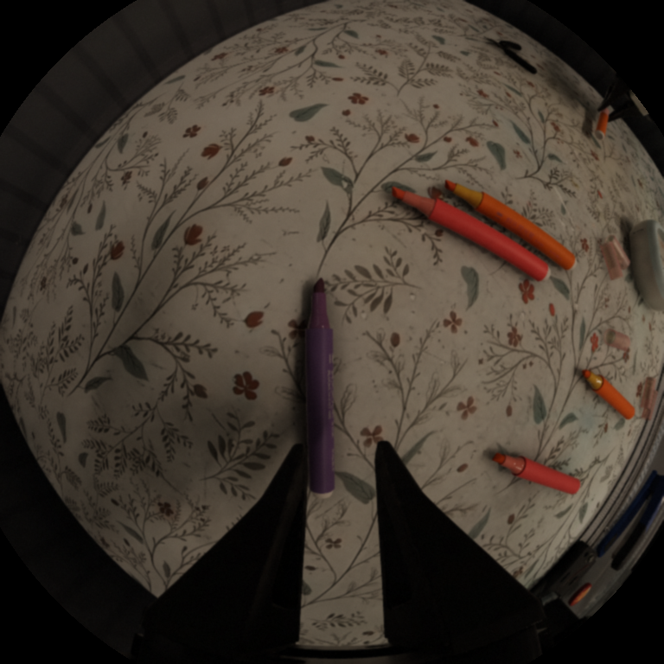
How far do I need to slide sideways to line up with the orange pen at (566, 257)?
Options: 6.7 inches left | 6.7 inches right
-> 6.7 inches right
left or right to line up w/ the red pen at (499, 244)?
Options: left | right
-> right
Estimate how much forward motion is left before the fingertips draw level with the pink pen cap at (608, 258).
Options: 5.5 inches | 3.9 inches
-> 3.9 inches
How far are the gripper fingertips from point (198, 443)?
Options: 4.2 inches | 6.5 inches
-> 4.2 inches
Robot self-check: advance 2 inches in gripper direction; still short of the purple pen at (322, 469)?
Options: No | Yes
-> No
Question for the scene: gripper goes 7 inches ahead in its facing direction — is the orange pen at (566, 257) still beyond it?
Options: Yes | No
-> No
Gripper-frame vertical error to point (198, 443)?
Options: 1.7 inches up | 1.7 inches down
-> 1.7 inches down
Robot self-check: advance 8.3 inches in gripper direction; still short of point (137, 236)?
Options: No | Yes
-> No
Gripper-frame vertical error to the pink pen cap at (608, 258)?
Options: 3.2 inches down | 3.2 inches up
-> 3.2 inches up
